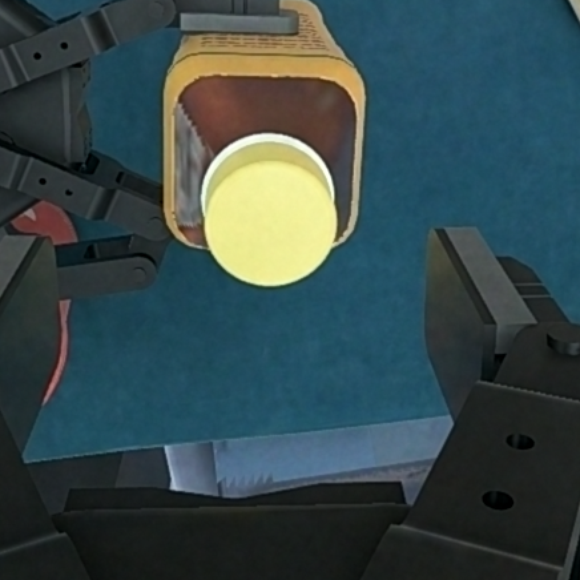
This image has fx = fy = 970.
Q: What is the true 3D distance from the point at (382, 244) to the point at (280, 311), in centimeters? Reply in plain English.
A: Looks like 7.6 centimetres.
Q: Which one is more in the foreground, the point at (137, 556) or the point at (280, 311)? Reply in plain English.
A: The point at (137, 556) sits closer.
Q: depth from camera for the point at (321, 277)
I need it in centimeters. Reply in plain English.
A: Looks like 59.8 centimetres.
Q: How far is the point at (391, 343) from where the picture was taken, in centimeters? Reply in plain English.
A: About 61.8 centimetres from the camera.
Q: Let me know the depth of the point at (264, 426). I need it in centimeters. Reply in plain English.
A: The depth is 64.0 centimetres.
